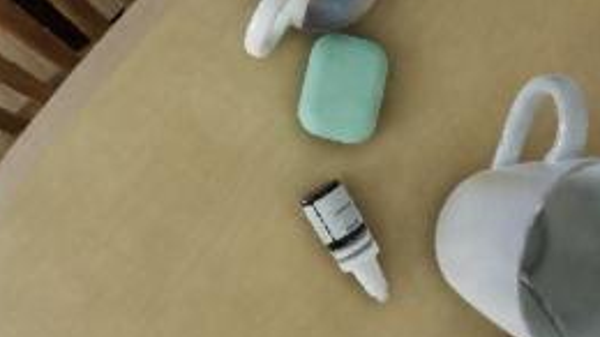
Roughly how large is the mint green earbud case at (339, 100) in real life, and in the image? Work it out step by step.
Actual span ~ 5.9 cm
Endpoints: (331, 138), (355, 37)
Span in pixels = sqrt((355 - 331)**2 + (138 - 37)**2) = 104 px
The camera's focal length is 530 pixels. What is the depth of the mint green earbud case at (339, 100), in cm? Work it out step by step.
Distance from the camera = focal length * actual span / span in pixels = 530 * 5.9 / 104 = 30.1 cm
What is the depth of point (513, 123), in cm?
24.5
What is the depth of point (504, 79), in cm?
29.9
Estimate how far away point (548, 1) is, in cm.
29.6
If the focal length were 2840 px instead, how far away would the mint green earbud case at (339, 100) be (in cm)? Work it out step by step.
Distance from the camera = focal length * actual span / span in pixels = 2840 * 5.9 / 104 = 161.1 cm
